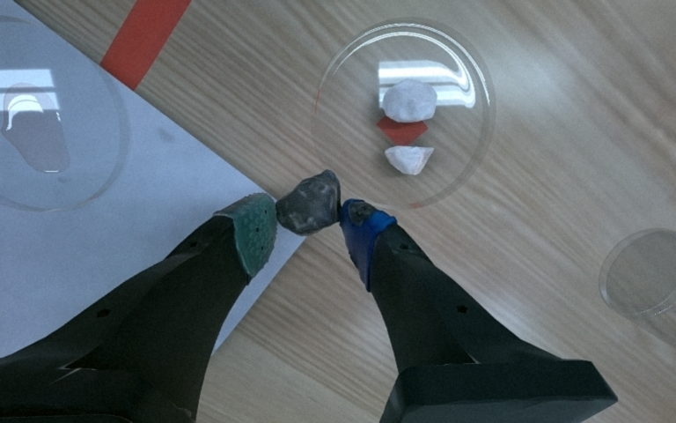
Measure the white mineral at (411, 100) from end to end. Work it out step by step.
True size: about 2.6 cm
Endpoints: (383, 96), (435, 105)
Size in the image = sqrt((435 - 383)^2 + (105 - 96)^2) = 53 px
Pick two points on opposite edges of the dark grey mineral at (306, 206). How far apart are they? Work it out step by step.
True size: about 2.9 cm
Endpoints: (278, 221), (340, 191)
Size in the image = sqrt((340 - 278)^2 + (221 - 191)^2) = 69 px
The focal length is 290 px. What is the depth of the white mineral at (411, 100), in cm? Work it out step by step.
Distance from the camera = focal length * true size / size in the image = 290 * 2.6 / 53 = 14.2 cm
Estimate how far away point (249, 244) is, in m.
0.096
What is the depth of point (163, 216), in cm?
16.1
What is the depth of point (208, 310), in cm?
8.2
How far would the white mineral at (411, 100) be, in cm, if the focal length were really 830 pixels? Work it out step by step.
Distance from the camera = focal length * true size / size in the image = 830 * 2.6 / 53 = 40.7 cm
